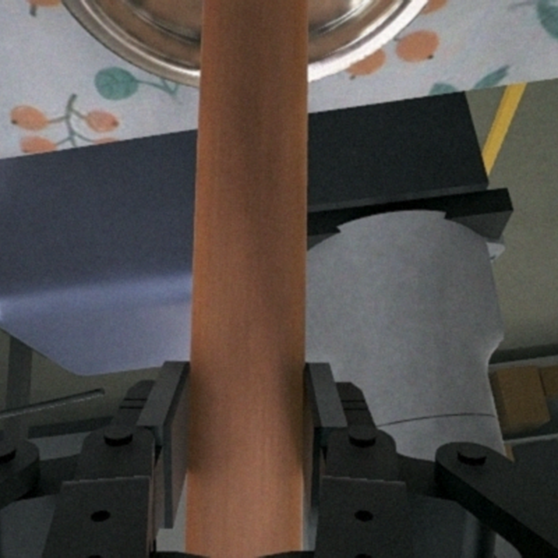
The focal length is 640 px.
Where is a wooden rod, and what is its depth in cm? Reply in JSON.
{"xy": [257, 161], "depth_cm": 14.6}
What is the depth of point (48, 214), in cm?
52.0
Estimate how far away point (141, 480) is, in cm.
9.1
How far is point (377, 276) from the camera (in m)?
0.438
